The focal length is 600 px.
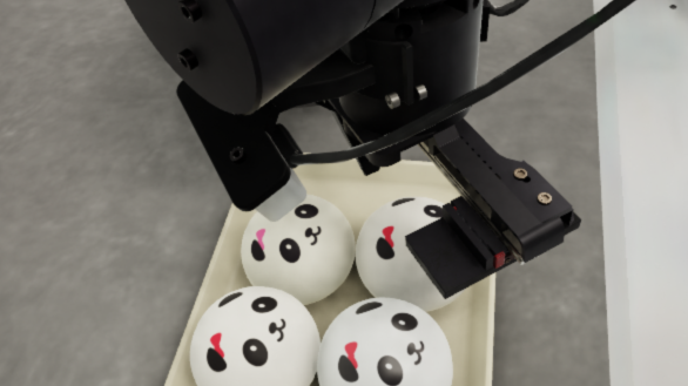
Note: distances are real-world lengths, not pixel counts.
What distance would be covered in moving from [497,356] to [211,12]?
262 mm

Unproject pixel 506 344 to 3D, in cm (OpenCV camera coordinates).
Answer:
(9.1, 8.4, 33.5)

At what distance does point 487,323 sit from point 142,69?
36.7 cm

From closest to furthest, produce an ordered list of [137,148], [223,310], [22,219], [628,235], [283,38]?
[283,38] < [223,310] < [628,235] < [22,219] < [137,148]

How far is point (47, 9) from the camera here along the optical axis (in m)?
0.597

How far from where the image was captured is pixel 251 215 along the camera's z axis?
0.402 meters

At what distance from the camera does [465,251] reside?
0.746 feet

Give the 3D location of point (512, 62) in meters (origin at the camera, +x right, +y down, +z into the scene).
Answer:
(0.135, -0.104, 0.480)

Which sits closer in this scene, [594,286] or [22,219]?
[594,286]

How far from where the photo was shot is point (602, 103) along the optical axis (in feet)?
1.449

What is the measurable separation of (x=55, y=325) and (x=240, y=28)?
1.015ft

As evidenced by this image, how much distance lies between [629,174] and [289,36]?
327 mm

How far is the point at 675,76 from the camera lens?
44.8 cm

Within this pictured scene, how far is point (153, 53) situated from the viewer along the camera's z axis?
1.754 feet

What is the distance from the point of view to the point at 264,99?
151 mm

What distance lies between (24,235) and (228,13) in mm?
357

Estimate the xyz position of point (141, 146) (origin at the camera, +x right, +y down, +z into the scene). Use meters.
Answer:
(-0.157, -0.036, 0.462)

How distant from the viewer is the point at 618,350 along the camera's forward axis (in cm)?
32.7

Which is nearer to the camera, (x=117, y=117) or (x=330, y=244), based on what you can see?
(x=330, y=244)

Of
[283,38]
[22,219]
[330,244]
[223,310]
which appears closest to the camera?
[283,38]

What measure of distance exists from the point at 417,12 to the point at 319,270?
0.591ft

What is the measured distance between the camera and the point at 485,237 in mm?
221

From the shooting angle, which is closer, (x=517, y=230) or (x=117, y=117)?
(x=517, y=230)
